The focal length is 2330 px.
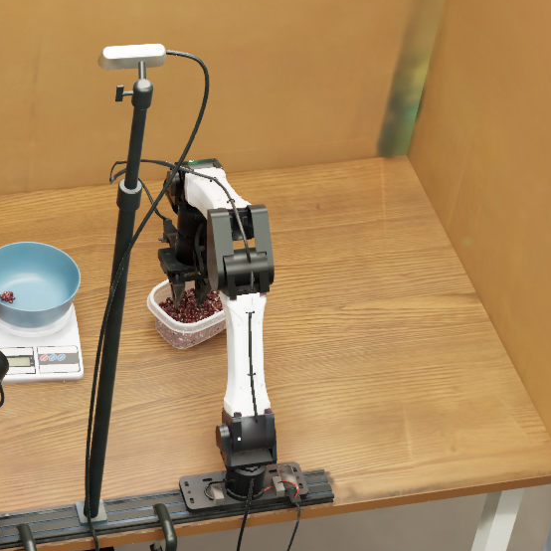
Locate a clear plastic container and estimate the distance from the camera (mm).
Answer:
(179, 337), 3926 mm

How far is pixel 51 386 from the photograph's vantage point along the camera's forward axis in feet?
12.64

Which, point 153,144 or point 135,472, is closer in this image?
point 135,472

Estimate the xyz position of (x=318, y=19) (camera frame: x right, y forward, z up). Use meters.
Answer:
(0.076, 4.109, 0.451)

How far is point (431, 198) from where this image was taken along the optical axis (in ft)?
14.13

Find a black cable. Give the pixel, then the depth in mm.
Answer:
(194, 57), 3081 mm

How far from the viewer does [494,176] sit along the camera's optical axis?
158.48 inches

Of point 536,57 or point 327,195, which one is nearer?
point 536,57

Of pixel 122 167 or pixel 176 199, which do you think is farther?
pixel 122 167

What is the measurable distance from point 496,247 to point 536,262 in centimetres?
16.1

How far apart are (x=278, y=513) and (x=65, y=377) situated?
434 millimetres

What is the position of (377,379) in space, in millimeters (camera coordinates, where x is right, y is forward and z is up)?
(173, 3961, -177)

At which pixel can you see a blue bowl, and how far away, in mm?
(13, 267), 3959 mm

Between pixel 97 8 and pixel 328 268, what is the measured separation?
622mm

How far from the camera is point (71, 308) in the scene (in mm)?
3936

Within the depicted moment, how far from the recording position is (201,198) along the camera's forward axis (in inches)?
144.69

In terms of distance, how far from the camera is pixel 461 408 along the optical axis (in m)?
3.94

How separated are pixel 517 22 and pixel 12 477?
1.12 metres

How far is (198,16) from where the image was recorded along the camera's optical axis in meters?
4.03

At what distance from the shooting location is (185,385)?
389.3 cm
